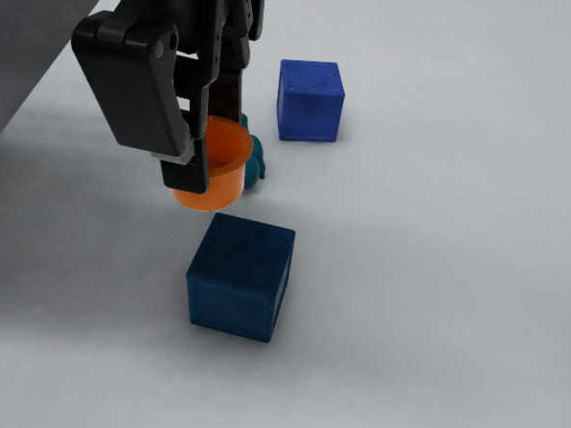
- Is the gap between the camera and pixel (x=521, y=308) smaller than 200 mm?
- No
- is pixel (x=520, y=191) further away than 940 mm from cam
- No
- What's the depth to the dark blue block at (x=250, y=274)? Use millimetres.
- Approximately 312 mm.
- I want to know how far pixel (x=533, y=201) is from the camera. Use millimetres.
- Around 457 mm.
